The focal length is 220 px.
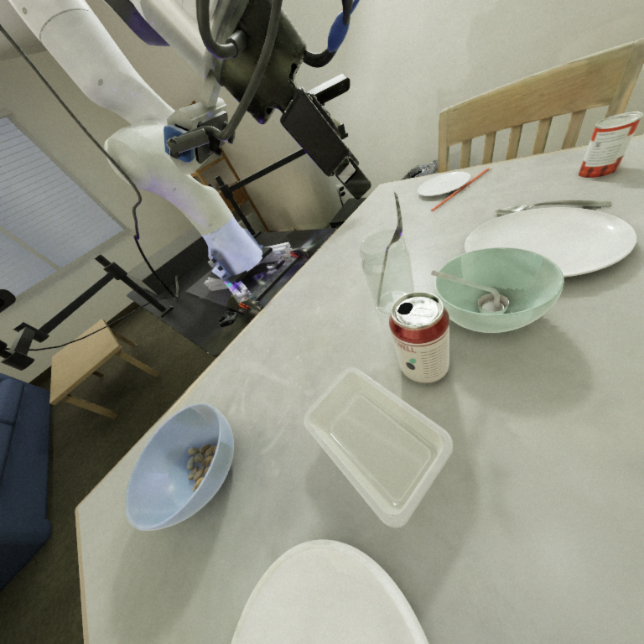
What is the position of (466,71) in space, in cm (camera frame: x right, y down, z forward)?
(74.2, -128.4, 113.9)

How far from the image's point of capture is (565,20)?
904 mm

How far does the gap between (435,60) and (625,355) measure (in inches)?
67.17

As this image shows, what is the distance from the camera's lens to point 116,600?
0.912 feet

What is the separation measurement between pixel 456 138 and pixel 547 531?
3.259 ft

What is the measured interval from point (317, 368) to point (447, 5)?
5.819 feet

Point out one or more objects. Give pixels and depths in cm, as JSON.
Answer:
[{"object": "blue bowl", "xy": [151, 478], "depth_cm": 32.9}, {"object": "white plate", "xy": [452, 183], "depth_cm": 65.0}, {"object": "clear plastic food container", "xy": [401, 464], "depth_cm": 25.9}, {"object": "chair", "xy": [561, 87], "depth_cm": 57.5}]

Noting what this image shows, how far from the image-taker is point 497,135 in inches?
48.97

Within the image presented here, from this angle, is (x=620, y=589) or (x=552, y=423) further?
(x=552, y=423)

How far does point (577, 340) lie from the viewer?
0.275 metres

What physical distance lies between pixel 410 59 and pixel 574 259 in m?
1.601

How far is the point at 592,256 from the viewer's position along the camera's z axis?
0.335 metres

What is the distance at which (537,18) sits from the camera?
93.3cm

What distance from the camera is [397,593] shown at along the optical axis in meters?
0.151

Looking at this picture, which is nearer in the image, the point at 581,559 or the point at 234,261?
the point at 581,559

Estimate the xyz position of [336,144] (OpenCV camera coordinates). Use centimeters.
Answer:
(1.3, -15.4, 19.2)

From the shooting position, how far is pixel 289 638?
19.3 cm

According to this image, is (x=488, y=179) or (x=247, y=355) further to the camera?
(x=488, y=179)
